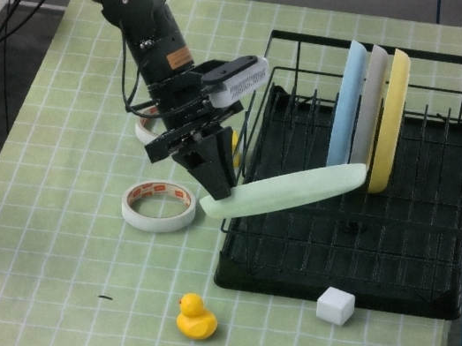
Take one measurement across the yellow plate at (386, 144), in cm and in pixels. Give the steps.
Physical size ≈ 17.5 cm
Edge pixels: (377, 192), (404, 53)
Apparent size = √((404 - 377)² + (192 - 53)²) = 142 px
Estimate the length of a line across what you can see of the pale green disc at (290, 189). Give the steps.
Physical size ≈ 17.7 cm
Edge pixels: (203, 209), (364, 174)
Apparent size = √((364 - 203)² + (209 - 174)²) = 165 px
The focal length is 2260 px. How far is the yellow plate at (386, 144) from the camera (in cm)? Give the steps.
Distance from the camera = focal length · physical size / apparent size = 2260 · 17.5 / 142 = 278.5 cm
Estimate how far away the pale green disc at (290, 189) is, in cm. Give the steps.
Distance from the camera = focal length · physical size / apparent size = 2260 · 17.7 / 165 = 242.4 cm
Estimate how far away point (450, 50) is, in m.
3.179
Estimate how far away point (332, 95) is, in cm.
306.5
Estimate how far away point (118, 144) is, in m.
2.948
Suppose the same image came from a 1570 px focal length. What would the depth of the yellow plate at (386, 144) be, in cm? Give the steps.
Distance from the camera = focal length · physical size / apparent size = 1570 · 17.5 / 142 = 193.5 cm
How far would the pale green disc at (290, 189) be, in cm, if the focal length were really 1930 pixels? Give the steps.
Distance from the camera = focal length · physical size / apparent size = 1930 · 17.7 / 165 = 207.0 cm
